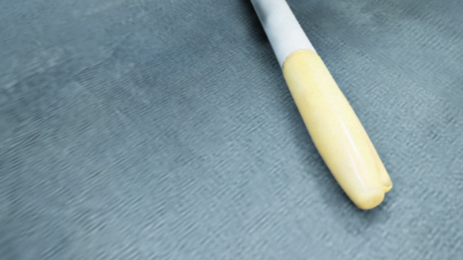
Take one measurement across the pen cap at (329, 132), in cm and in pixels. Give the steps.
Physical span: about 1.4 cm
Opposite edges: (313, 142), (357, 117)
Apparent span = sqrt((357 - 313)^2 + (142 - 117)^2) = 51 px
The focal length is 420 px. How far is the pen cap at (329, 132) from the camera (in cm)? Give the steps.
Depth = focal length * physical span / apparent span = 420 * 1.4 / 51 = 11.5 cm
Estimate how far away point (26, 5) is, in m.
0.17
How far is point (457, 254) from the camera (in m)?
0.10
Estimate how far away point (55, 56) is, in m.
0.14
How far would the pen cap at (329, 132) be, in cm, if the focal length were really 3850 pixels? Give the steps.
Depth = focal length * physical span / apparent span = 3850 * 1.4 / 51 = 105.7 cm
